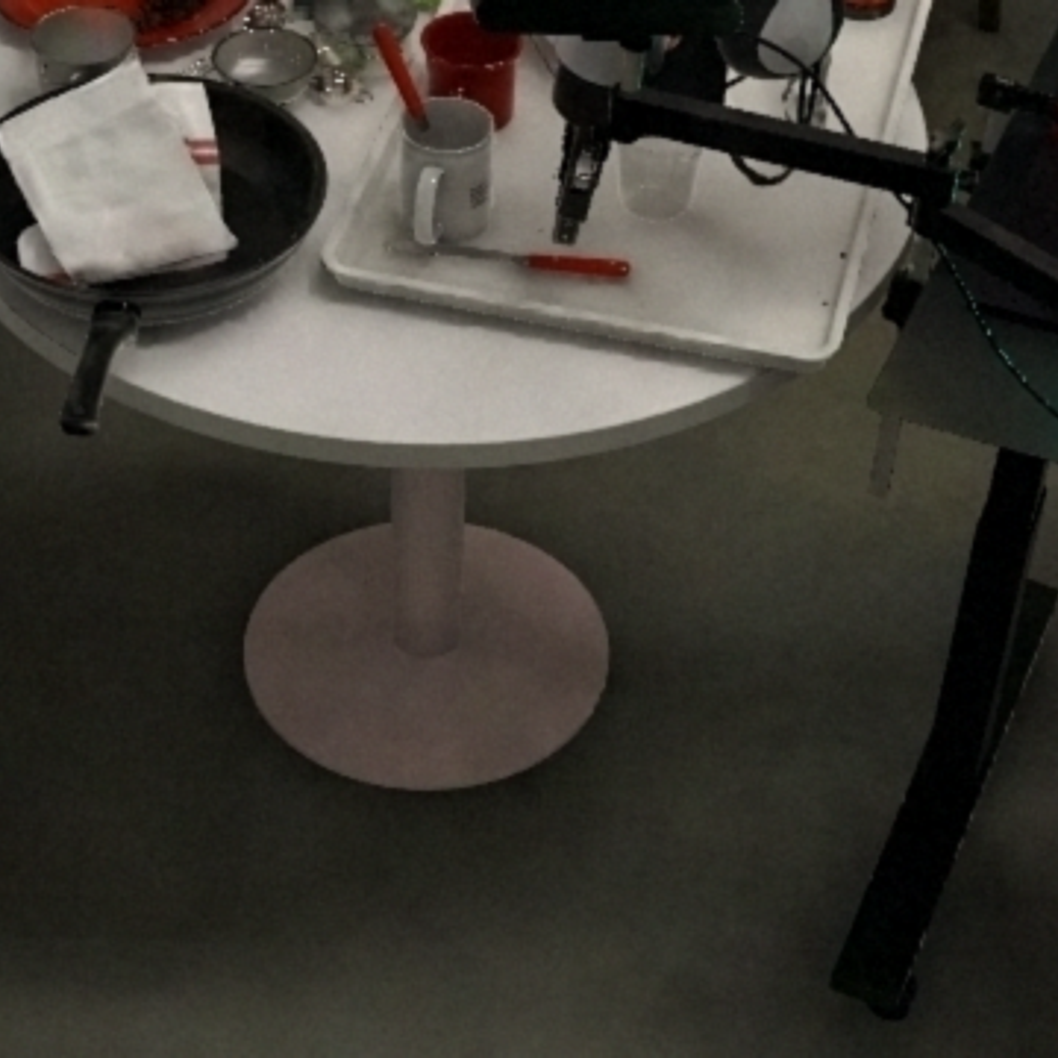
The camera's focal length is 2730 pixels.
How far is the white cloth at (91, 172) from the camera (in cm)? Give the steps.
Physical size: about 17.2 cm
Opposite edges: (18, 188), (216, 147)
Size in the image = sqrt((216 - 18)^2 + (188 - 147)^2) = 202 px
Depth = focal length * physical size / size in the image = 2730 * 17.2 / 202 = 232.5 cm
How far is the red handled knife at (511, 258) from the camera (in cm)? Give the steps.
Physical size: about 21.1 cm
Opposite edges: (385, 247), (631, 269)
Size in the image = sqrt((631 - 385)^2 + (269 - 247)^2) = 247 px
Depth = focal length * physical size / size in the image = 2730 * 21.1 / 247 = 233.2 cm
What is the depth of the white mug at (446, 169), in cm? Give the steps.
Physical size: about 12.5 cm
Opposite edges: (446, 97), (446, 243)
Size in the image = 243 - 97 = 146 px
Depth = focal length * physical size / size in the image = 2730 * 12.5 / 146 = 233.7 cm
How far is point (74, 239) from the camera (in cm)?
225.7
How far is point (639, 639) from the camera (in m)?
3.033
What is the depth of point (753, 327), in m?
2.287
